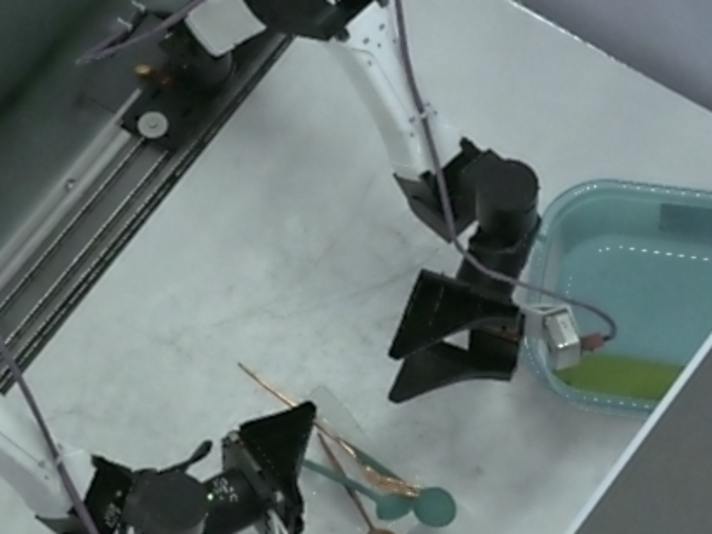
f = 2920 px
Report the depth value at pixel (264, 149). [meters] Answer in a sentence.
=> Its depth is about 3.07 metres.
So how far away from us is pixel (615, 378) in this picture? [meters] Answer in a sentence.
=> The depth is 2.91 metres.
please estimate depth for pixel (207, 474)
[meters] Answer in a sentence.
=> Its depth is about 2.90 metres.
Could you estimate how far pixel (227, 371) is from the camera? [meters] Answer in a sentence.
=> It's about 2.95 metres away.
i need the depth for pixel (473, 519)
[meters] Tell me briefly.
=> Somewhere near 2.87 metres.
